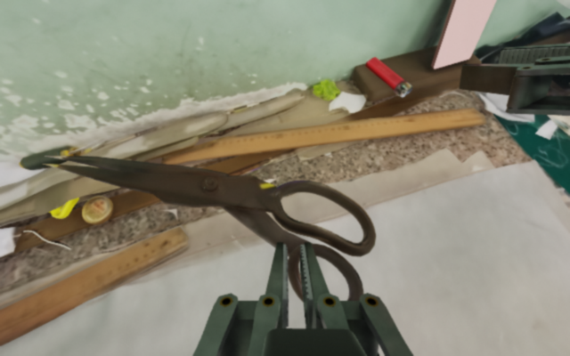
The range from the camera to the dark brown tailor scissors @ [179, 188] is 19.0 cm.
The vector from the phone @ [461, 27] to the brown ruler @ [372, 111] has a length of 16.1 cm.
The z-distance from the camera to the spot at [476, 32] is 33.4 cm.
In this image, the depth of the long wooden ruler @ [337, 132] is roughly 33.6 cm.
Along the camera's viewing axis, the brown ruler @ [372, 111] is 36.0 cm out.
From the lens, the phone @ [461, 27] is about 32.0 cm away.
